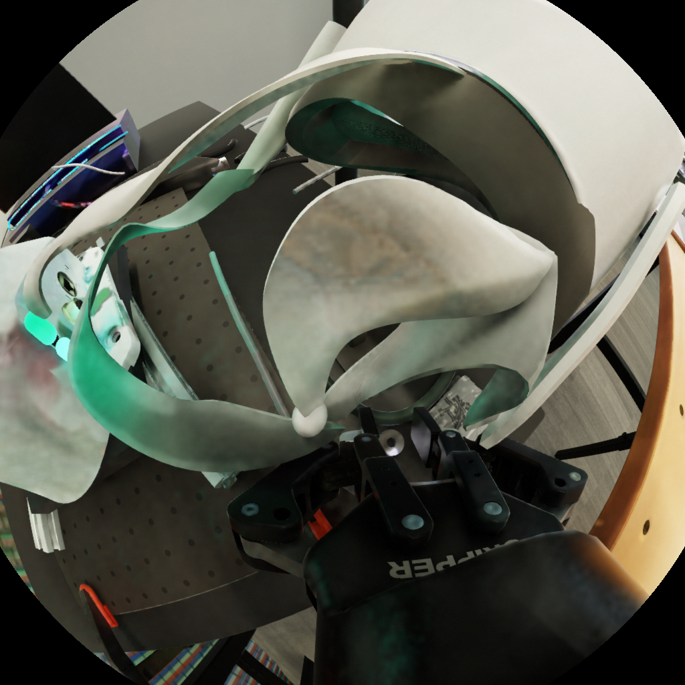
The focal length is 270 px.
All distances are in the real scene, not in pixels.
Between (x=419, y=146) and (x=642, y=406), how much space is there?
0.88m

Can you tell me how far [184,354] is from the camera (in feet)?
0.61

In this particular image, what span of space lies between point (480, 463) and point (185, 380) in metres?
0.19

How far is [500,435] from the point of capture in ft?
0.26

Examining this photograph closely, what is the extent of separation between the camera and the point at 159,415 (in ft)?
0.26

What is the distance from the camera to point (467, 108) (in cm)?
5.1

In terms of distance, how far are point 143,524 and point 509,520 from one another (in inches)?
8.73

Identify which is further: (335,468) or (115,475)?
(115,475)

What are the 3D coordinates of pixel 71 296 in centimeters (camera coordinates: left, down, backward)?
(18.8, -3.2, -12.2)

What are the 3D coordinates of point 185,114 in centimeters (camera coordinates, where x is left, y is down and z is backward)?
(43.3, -62.9, -48.4)

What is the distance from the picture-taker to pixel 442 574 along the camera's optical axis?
31mm

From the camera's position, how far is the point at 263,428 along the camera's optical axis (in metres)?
0.08

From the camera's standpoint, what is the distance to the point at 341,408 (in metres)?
0.08

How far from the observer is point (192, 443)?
0.08m

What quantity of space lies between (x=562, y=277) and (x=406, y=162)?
0.404 ft

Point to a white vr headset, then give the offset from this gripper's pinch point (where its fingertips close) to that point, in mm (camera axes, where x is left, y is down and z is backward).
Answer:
(413,80), offset (8, -132, 108)

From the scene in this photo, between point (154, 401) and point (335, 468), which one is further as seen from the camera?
point (335, 468)

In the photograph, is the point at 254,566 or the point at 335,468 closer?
the point at 254,566
